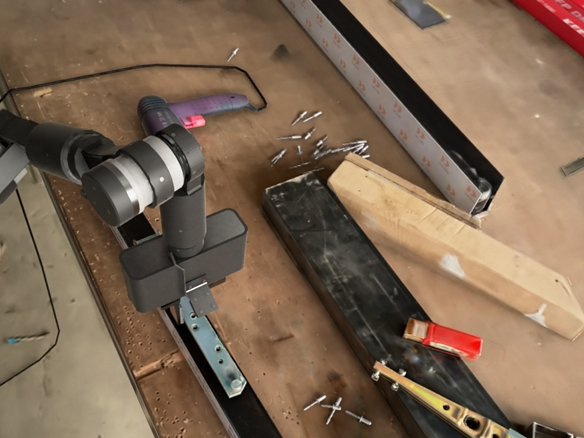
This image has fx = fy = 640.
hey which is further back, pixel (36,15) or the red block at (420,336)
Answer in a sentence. Of pixel (36,15) and the red block at (420,336), the more distant from the viewpoint is pixel (36,15).
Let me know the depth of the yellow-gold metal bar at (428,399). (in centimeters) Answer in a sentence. The camera depth at the yellow-gold metal bar at (428,399) is 79.8 cm.
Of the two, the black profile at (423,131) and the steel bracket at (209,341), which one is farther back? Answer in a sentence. Between the black profile at (423,131) and the steel bracket at (209,341), the one lying at greater depth is the black profile.
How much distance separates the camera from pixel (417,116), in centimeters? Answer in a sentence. The distance between the camera and pixel (417,116) comes out to 116.7 cm.
